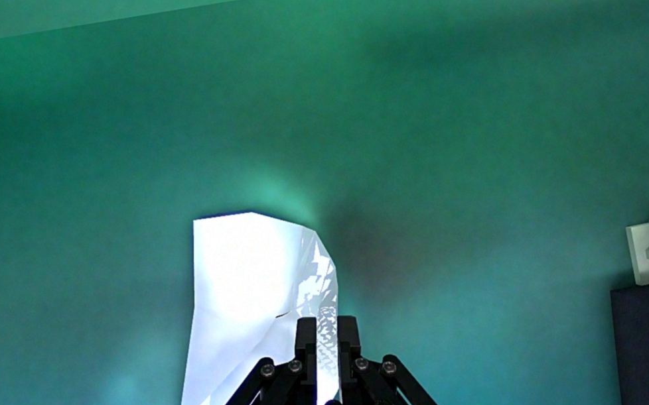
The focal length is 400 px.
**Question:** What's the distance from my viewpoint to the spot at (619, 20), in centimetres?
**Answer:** 24.3 centimetres

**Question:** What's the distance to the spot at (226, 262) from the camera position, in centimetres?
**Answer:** 22.3 centimetres

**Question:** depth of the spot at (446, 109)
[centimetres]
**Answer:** 23.7 centimetres

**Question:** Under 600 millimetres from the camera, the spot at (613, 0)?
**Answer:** yep

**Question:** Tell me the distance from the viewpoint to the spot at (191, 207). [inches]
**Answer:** 9.0 inches

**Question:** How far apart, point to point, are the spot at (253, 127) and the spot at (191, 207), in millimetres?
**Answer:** 58 millimetres

